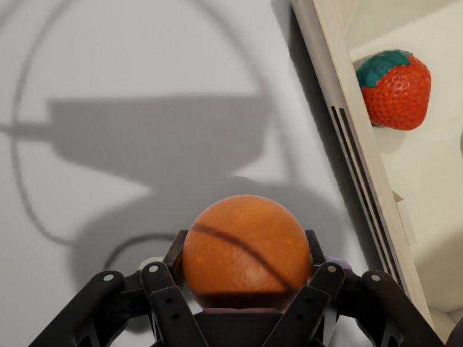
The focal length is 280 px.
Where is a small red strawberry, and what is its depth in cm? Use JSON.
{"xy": [383, 86], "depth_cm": 15.1}
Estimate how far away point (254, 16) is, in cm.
17.9
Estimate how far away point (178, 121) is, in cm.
20.0
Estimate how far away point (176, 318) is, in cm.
10.0
